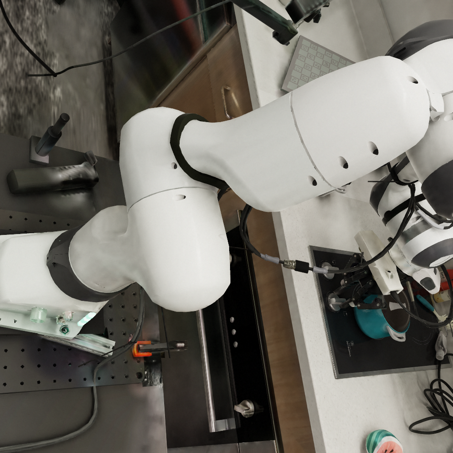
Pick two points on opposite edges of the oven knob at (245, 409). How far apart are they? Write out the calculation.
True span ≈ 3.8 cm
Opposite edges: (241, 402), (249, 417)
Span in the image = sqrt((249 - 241)^2 + (417 - 402)^2) = 17 px
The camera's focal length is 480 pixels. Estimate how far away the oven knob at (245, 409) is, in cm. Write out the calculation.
Distance from the camera = focal length * true span / span in the image = 480 * 3.8 / 17 = 107.3 cm
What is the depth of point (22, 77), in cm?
184.6
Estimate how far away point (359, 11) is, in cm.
179.8
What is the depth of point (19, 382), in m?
0.746
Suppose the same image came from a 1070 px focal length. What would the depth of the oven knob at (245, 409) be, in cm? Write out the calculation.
Distance from the camera = focal length * true span / span in the image = 1070 * 3.8 / 17 = 239.2 cm
